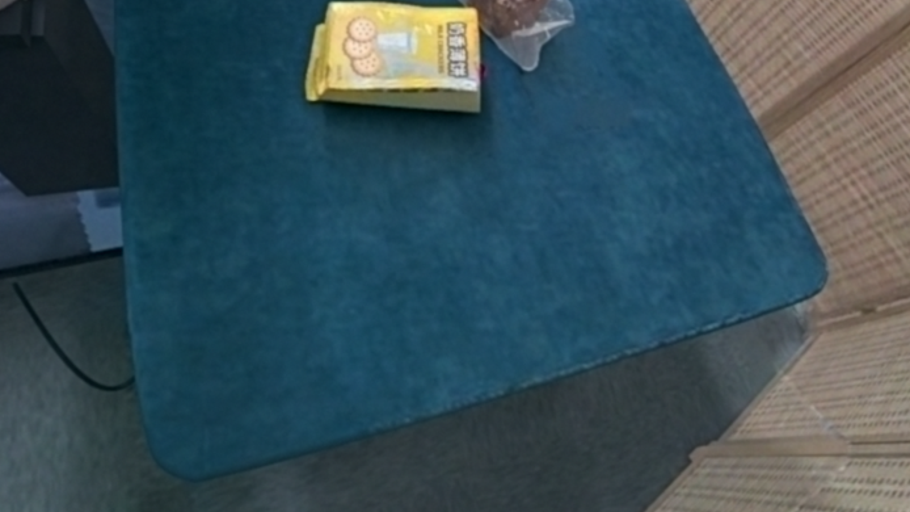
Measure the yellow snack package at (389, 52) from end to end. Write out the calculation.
Real span ≈ 18.6 cm
Edges: (312, 47), (479, 59)
Span in the image = √((479 - 312)² + (59 - 47)²) = 167 px
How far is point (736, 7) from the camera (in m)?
1.363
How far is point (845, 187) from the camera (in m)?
1.294
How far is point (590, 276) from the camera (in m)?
0.563
